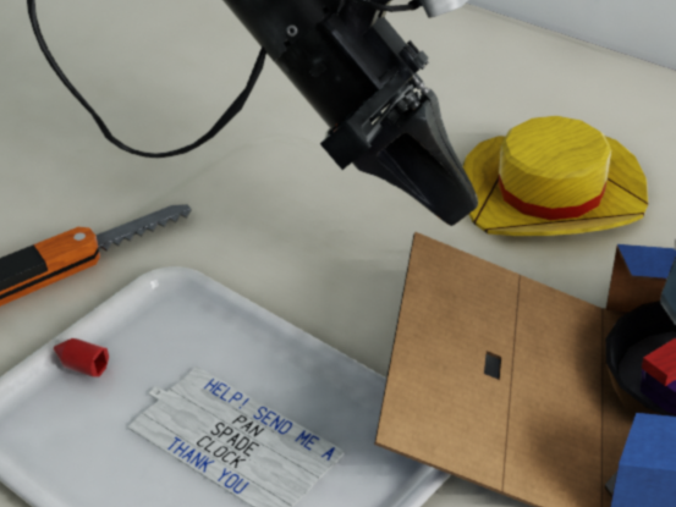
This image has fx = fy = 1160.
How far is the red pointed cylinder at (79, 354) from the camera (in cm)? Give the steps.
True span ≈ 3.6 cm
Endpoints: (53, 346), (107, 364)
Apparent span = √((107 - 53)² + (364 - 346)²) = 57 px
Distance = focal length · true span / apparent span = 1160 · 3.6 / 57 = 73.3 cm
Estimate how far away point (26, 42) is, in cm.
104.9
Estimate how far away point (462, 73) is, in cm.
96.3
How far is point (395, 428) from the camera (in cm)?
61.8
